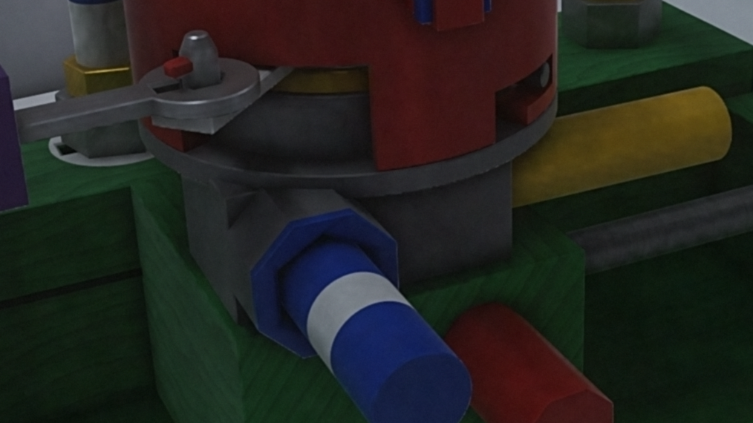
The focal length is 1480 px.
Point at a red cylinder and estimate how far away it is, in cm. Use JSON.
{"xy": [506, 384], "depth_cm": 25.3}
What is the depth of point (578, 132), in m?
0.279
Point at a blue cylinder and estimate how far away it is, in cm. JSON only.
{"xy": [347, 290], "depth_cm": 22.6}
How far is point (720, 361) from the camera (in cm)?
33.3
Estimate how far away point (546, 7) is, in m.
0.258
